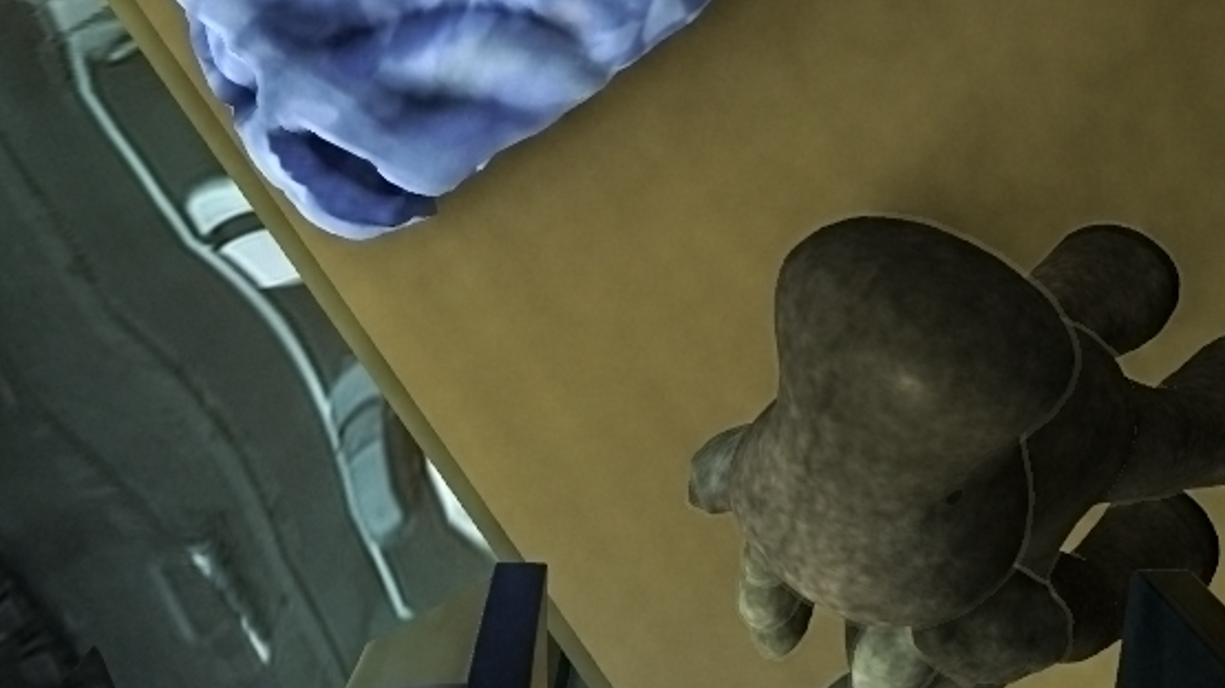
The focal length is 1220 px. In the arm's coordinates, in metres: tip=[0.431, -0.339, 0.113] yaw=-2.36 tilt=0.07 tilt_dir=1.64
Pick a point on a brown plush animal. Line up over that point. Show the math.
Brown plush animal: at (943, 503)
Where the gripper would land: (794, 461)
Error right in the image: about 0.024 m
Error up in the image: about -0.004 m
Image right, in the arm's axes = (cos(yaw), sin(yaw)) = (cos(-2.36), sin(-2.36)) = (-0.710, -0.704)
Image up, in the arm's axes = (-sin(yaw), cos(yaw)) = (0.704, -0.710)
Move = error right * image right + error up * image up = 0.024 * (-0.710, -0.704) + (-0.004) * (0.704, -0.710) = (-0.020, -0.014) m
New position = tip + move = (0.431, -0.339) + (-0.020, -0.014) = (0.411, -0.353) m
Length of the move = sqrt((-0.020)^2 + (-0.014)^2) = 0.024 m
Lined up before moving (within 0.02 m)? 0.024 >= 0.02, so no
